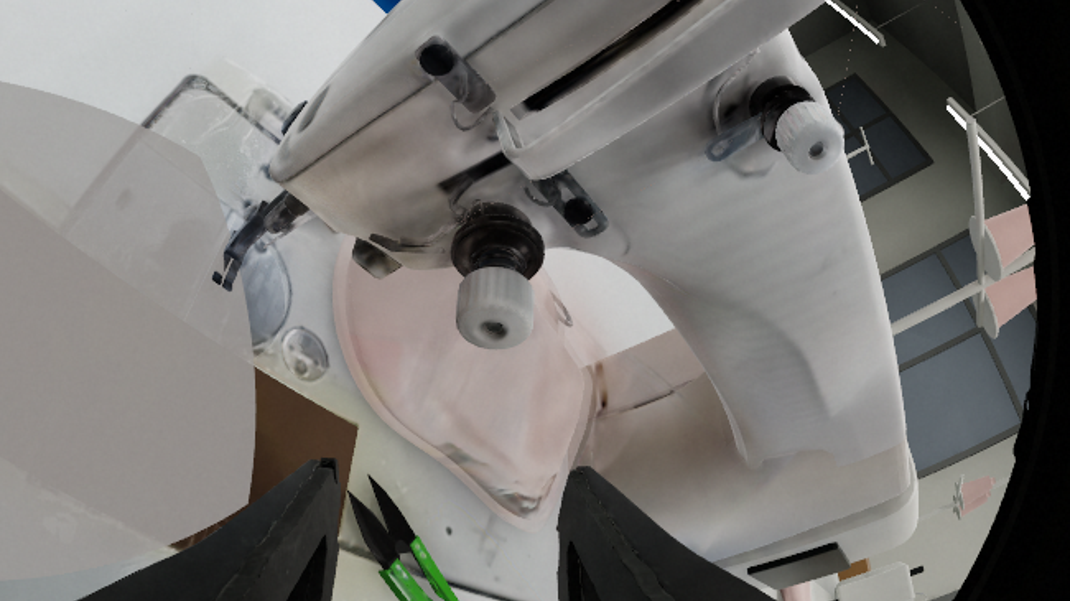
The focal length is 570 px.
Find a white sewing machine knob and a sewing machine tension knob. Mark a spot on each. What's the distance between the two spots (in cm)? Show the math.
White sewing machine knob: pixel (795, 147), depth ≈ 10.0 cm
Sewing machine tension knob: pixel (512, 302), depth ≈ 12.9 cm
Difference across the image ≈ 6.6 cm
Depth difference = 12.9 − 10.0 = 2.9 cm
Distance = √(difference across the image² + depth difference²) = √(6.6² + 2.9²) = 7.2 cm
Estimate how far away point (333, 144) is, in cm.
15.3
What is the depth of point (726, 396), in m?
0.221
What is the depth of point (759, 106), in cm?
11.3
